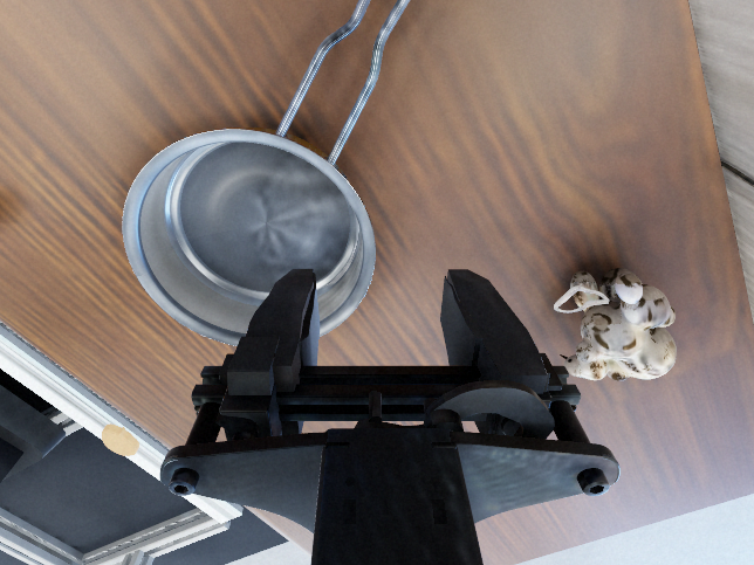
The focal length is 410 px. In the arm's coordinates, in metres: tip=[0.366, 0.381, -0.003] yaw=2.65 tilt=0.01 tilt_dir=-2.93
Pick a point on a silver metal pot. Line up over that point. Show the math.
Silver metal pot: at (204, 275)
Spot straight below the gripper: (375, 230)
Error right in the image ~ -0.083 m
Error up in the image ~ -0.022 m
Image right, in the arm's axes = (cos(yaw), sin(yaw)) = (cos(2.65), sin(2.65)) = (-0.882, 0.472)
Image up, in the arm's axes = (-sin(yaw), cos(yaw)) = (-0.472, -0.882)
Move = error right * image right + error up * image up = -0.083 * (-0.882, 0.472) + (-0.022) * (-0.472, -0.882) = (0.084, -0.020) m
Target = tip + move = (0.366, 0.381) + (0.084, -0.020) = (0.450, 0.361) m
Length of the move = sqrt(0.084**2 + (-0.020)**2) = 0.086 m
Lined up before the move (within 0.02 m)? 0.086 >= 0.02, so no
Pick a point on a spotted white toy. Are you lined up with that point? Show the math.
Spotted white toy: at (628, 348)
Spot straight below the gripper: (375, 230)
Error right in the image ~ 0.112 m
Error up in the image ~ -0.041 m
Image right, in the arm's axes = (cos(yaw), sin(yaw)) = (cos(2.65), sin(2.65)) = (-0.882, 0.472)
Image up, in the arm's axes = (-sin(yaw), cos(yaw)) = (-0.472, -0.882)
Move = error right * image right + error up * image up = 0.112 * (-0.882, 0.472) + (-0.041) * (-0.472, -0.882) = (-0.079, 0.089) m
Target = tip + move = (0.366, 0.381) + (-0.079, 0.089) = (0.287, 0.470) m
Length of the move = sqrt((-0.079)**2 + 0.089**2) = 0.119 m
Lined up (within 0.02 m)? 0.119 >= 0.02, so no
